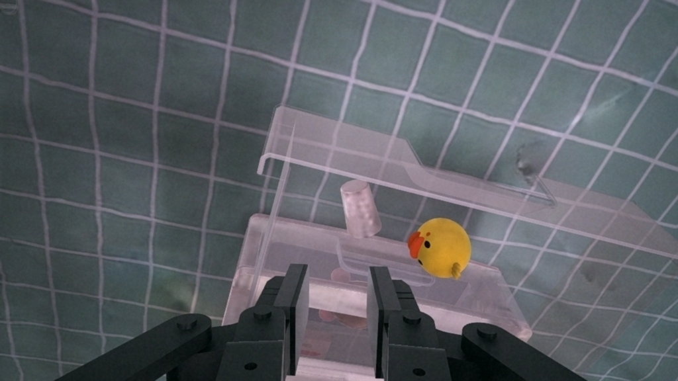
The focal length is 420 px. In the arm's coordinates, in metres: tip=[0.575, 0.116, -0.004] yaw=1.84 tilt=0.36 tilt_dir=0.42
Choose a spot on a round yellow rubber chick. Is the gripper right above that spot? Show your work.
Round yellow rubber chick: pixel (443, 249)
Where the gripper would land: (332, 174)
Gap right in the picture ~ 0.059 m
Gap up in the picture ~ -0.029 m
Picture right, in the arm's axes = (cos(yaw), sin(yaw)) = (cos(1.84), sin(1.84)) = (-0.266, 0.964)
Picture up, in the arm's axes = (-sin(yaw), cos(yaw)) = (-0.964, -0.266)
Move = gap right * picture right + gap up * picture up = 0.059 * (-0.266, 0.964) + (-0.029) * (-0.964, -0.266) = (0.012, 0.065) m
Goal = tip + move = (0.575, 0.116) + (0.012, 0.065) = (0.587, 0.181) m
Length of the move = sqrt(0.012**2 + 0.065**2) = 0.066 m
Lined up (within 0.02 m)? 0.066 >= 0.02, so no
